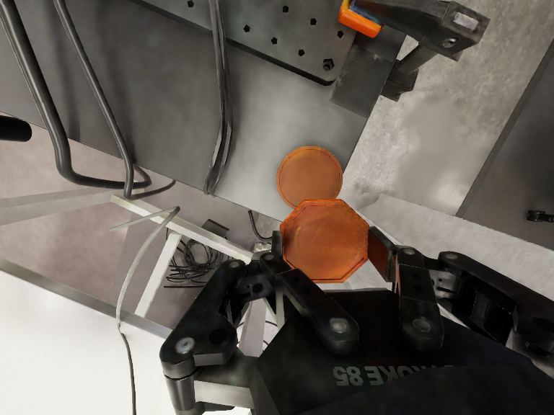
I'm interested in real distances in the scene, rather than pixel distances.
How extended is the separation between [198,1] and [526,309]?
28.1cm

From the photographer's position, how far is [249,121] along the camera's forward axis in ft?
0.710

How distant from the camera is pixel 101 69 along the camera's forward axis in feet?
0.687

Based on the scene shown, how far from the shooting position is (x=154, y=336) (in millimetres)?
397

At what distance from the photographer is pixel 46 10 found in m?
0.201

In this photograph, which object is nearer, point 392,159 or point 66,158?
point 66,158

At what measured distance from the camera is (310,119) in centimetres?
21.5

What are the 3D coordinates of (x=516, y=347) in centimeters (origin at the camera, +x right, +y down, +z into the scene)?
(7.9, 4.7, 7.4)

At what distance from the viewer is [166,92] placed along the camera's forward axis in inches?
8.37

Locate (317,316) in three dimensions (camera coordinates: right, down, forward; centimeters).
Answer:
(1.4, 3.6, 7.3)

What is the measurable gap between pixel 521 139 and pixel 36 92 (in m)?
1.587

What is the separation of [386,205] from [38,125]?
100.3 centimetres

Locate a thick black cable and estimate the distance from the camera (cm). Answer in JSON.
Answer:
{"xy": [49, 120], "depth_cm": 19.2}

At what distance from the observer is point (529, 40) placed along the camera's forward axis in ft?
3.101

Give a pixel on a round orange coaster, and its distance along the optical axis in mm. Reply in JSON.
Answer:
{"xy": [303, 179], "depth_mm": 223}

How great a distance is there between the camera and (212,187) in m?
0.217

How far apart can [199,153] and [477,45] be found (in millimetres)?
1350

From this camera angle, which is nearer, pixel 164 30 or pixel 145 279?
pixel 164 30

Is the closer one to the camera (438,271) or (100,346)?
(438,271)
